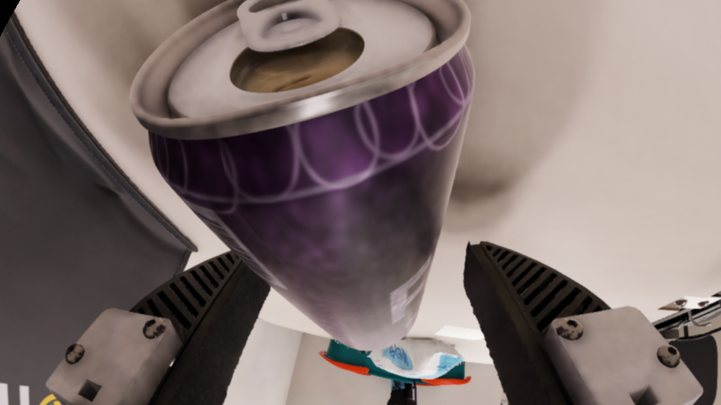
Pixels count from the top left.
end effector to the light blue packet located at (419, 366) axial = 0.17 m.
tip-to-surface at (701, 337) offset = 0.41 m right; 0.16 m down; 0.02 m forward.
the surface at (65, 152) distance from viewpoint = 0.10 m.
the surface at (440, 254) distance (gripper tips) = 0.06 m.
claw alignment to the light blue packet located at (419, 366) = 0.06 m right; 0.27 m down.
the surface at (65, 152) lateral side relative to the gripper = Left.
the surface at (65, 152) height off gripper centerline, wrist view = 0.07 m up.
